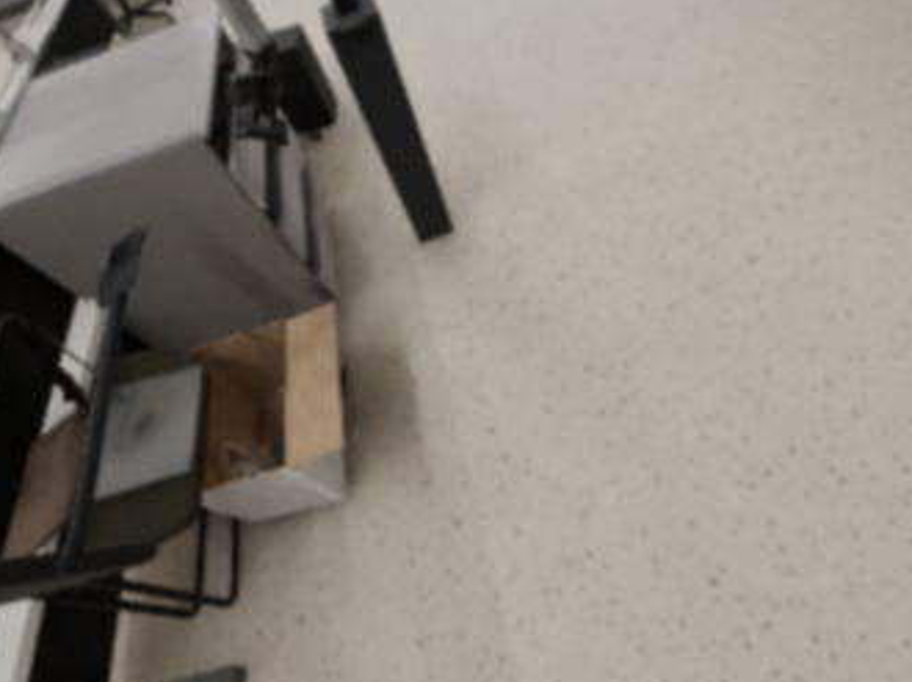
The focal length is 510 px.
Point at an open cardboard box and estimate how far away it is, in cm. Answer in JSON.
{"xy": [258, 398], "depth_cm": 171.3}
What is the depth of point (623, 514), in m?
1.277
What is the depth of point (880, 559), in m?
1.107
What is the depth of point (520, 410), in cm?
149.0
